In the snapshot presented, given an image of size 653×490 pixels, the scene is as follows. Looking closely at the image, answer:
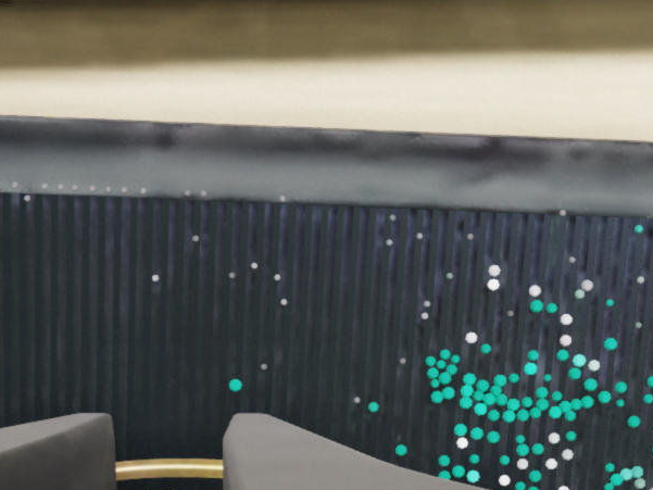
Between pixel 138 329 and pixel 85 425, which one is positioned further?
pixel 138 329

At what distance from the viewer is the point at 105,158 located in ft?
0.311

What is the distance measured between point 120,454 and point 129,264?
1.9 cm

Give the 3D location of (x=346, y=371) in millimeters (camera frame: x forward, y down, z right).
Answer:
(101, 12, 2)

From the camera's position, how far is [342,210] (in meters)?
0.097

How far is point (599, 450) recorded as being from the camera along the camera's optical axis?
0.340ft

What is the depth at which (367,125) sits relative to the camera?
9.8cm

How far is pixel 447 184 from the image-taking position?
9.7cm

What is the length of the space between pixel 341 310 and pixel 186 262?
0.016 metres

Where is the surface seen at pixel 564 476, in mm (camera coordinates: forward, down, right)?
(104, 23, 24)

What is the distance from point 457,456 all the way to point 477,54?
3.9 centimetres

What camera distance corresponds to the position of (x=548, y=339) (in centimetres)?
10.1

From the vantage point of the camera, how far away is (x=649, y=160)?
98 mm

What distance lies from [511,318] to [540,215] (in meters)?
0.010

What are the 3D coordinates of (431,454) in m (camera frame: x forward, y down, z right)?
(0.103, 0.021, 0.010)

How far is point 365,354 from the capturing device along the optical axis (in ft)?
0.329

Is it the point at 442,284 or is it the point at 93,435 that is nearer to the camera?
the point at 93,435

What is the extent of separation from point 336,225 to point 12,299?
0.105 ft

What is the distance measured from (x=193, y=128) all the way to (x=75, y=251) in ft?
0.054

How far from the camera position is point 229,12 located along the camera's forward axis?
0.096 m

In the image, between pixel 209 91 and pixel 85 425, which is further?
pixel 209 91
